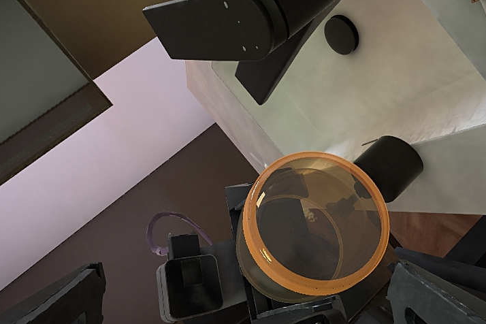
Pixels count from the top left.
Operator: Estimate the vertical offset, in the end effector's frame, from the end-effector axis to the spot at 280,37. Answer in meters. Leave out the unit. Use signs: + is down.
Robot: -0.060
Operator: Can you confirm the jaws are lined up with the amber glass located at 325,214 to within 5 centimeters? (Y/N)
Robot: Y.
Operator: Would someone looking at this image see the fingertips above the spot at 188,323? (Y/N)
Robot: Y.
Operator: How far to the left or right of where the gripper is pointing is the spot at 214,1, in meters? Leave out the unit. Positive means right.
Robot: -0.016
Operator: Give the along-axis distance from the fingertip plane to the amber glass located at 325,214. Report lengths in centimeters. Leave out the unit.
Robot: 4.0
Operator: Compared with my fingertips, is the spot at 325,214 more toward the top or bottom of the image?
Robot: Top.
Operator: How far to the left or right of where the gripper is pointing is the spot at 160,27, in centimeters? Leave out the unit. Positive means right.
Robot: -6.0
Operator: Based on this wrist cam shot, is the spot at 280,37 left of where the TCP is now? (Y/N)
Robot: N.
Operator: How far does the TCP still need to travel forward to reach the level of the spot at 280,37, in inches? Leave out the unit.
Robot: 4.6
